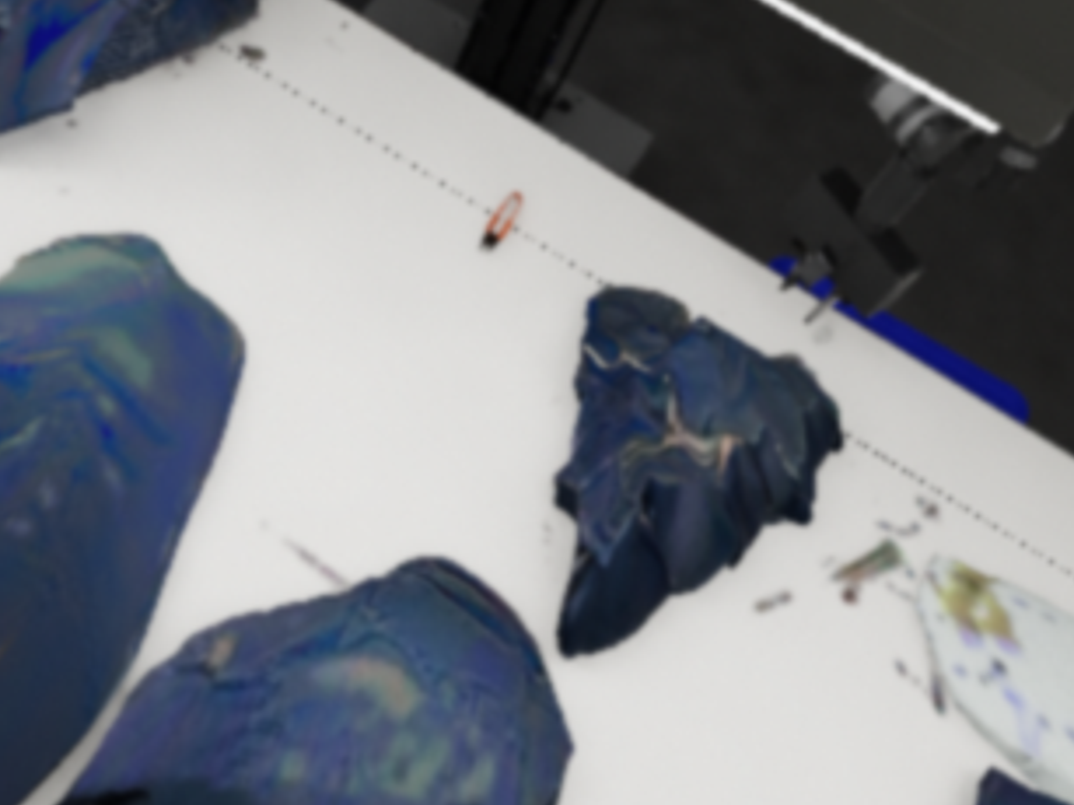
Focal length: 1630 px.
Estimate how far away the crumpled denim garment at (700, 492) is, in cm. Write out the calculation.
True size ≈ 29.5 cm
Edge pixels: (564, 466), (811, 513)
Apparent size = √((811 − 564)² + (513 − 466)²) = 251 px
Distance from the camera = focal length × true size ÷ apparent size = 1630 × 29.5 ÷ 251 = 191.6 cm
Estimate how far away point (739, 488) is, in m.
1.758
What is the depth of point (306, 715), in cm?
154.0
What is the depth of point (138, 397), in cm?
168.5
